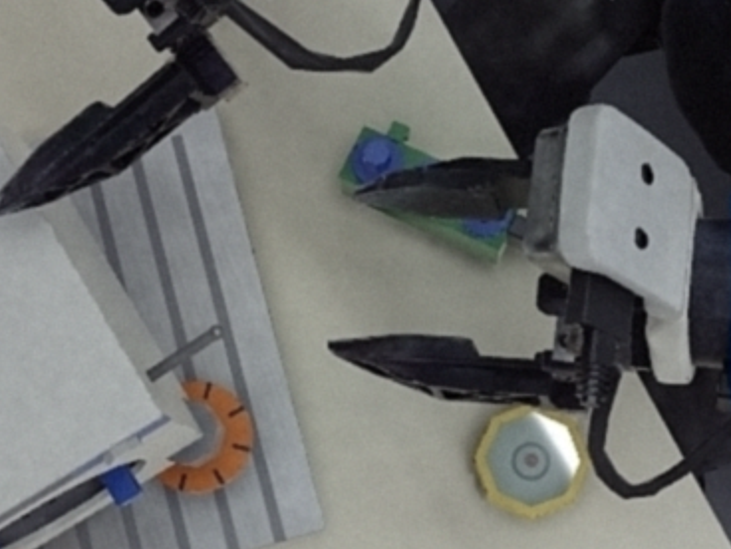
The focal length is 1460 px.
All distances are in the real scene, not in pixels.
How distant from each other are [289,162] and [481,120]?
91 mm

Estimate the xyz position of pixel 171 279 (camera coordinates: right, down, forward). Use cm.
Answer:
(-8.5, 0.2, 65.2)

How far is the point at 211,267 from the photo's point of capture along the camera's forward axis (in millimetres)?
653

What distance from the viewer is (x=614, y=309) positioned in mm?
415

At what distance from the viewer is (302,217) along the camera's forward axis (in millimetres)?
667

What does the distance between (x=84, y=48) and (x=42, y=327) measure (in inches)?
9.32

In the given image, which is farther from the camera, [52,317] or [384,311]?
[384,311]

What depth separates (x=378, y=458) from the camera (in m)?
0.64

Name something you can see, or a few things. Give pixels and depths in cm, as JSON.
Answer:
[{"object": "yellow-rimmed octagonal disc", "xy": [529, 468], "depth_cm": 62.3}]

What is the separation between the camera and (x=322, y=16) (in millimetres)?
690

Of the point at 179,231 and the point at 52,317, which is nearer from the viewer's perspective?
the point at 52,317

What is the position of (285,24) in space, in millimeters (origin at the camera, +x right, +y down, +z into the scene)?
(-37, -117, 689)

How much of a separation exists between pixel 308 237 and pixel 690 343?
0.24 m

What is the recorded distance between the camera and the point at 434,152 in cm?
67.2

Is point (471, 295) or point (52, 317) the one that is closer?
point (52, 317)

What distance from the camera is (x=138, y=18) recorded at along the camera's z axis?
693 millimetres

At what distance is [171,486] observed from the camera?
61.2 centimetres

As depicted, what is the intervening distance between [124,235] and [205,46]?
200mm
